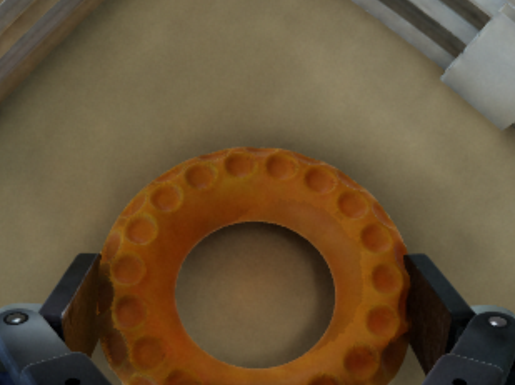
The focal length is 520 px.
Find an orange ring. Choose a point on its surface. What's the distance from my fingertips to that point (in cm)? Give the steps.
Where the fingertips would meet: at (254, 275), depth ≈ 15.4 cm
Orange ring: at (375, 284), depth ≈ 13.0 cm
Ahead = object depth − fingertip depth = 13.0 − 15.4 = -2.4 cm
Right of the fingertips ≈ 3.1 cm
Down from the fingertips ≈ -0.2 cm
Total distance = √(ahead² + right² + down²) = √((-2.4)² + 3.1² + (-0.2)²) = 3.9 cm
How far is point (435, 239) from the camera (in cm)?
16.8
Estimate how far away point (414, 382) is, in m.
0.155
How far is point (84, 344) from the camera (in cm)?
11.8
